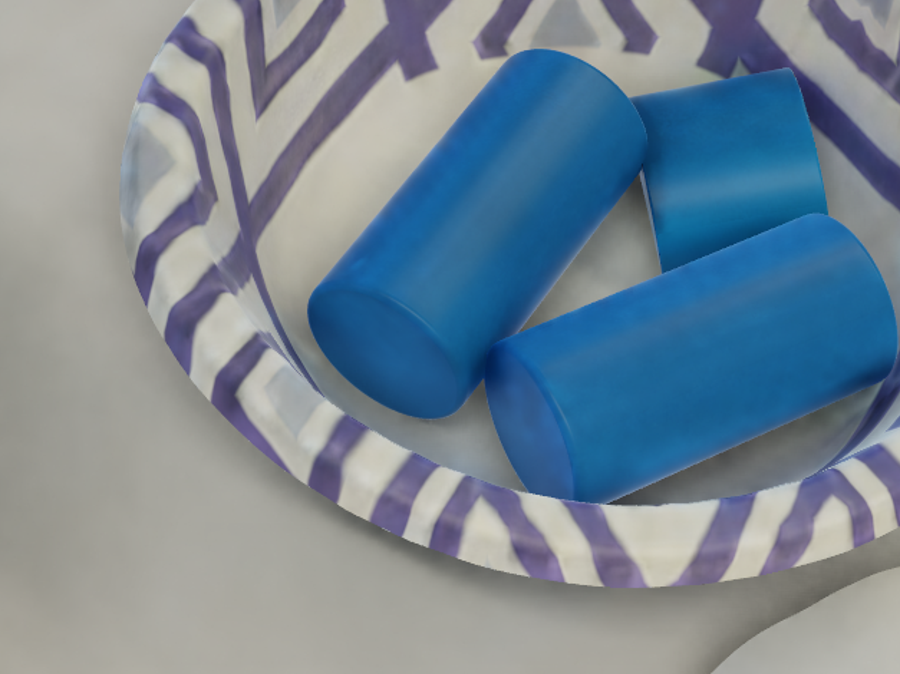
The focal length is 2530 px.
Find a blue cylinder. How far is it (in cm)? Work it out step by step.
Location: (386, 306)
Endpoints: (355, 387), (611, 80)
Span in pixels = √((611 - 355)² + (387 - 80)²) = 400 px
Physical span ≈ 6.5 cm
Depth = focal length · physical span / span in pixels = 2530 · 6.5 / 400 = 41.1 cm
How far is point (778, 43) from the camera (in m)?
0.445
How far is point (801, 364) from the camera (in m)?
0.392
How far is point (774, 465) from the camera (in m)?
0.405
